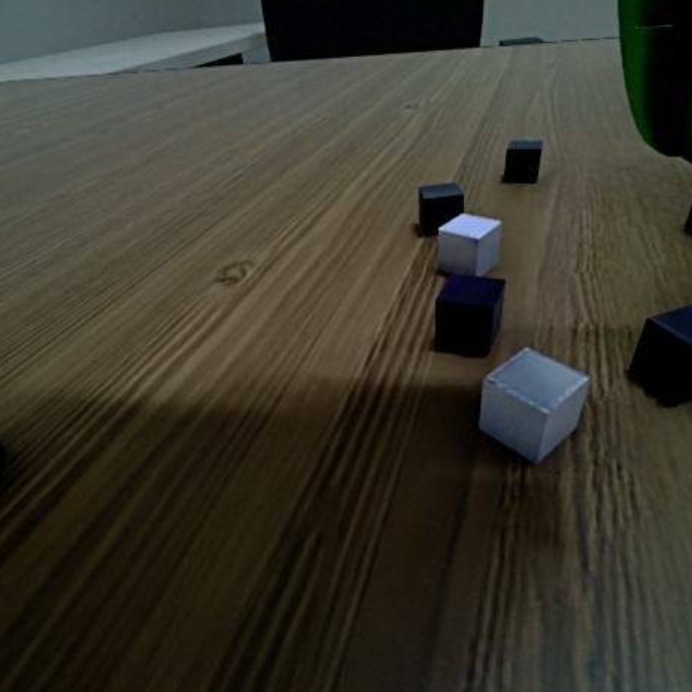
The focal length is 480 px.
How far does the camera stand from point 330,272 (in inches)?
5.01

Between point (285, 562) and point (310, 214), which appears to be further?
point (310, 214)

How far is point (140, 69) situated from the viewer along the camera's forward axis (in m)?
0.92

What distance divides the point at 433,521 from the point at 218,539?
0.03m

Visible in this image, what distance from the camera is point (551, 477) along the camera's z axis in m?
0.07

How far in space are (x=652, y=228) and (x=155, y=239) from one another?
145mm

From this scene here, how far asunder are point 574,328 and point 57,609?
97 mm

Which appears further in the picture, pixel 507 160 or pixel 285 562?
pixel 507 160

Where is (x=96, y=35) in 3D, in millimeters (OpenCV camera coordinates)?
(-761, -937, 1595)

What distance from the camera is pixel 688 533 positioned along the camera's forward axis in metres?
0.06

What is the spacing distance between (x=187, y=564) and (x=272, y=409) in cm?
3.1

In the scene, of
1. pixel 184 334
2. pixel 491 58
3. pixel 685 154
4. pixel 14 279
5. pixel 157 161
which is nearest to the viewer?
pixel 685 154

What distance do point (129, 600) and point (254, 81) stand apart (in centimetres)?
45.5

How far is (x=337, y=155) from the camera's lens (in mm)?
217

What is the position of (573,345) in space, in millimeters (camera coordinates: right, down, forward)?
(44, 0, 91)

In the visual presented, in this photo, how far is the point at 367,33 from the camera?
1079 mm

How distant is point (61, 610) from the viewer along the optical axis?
58mm

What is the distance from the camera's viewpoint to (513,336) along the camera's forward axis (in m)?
0.10

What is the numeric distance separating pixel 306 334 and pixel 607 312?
0.06m

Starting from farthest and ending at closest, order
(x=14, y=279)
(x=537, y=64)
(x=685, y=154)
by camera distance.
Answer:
(x=537, y=64)
(x=14, y=279)
(x=685, y=154)

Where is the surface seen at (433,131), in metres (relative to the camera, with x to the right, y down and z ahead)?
(0.041, -0.098, 0.233)

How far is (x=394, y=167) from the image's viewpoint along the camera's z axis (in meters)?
0.20

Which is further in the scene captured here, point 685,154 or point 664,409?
point 664,409
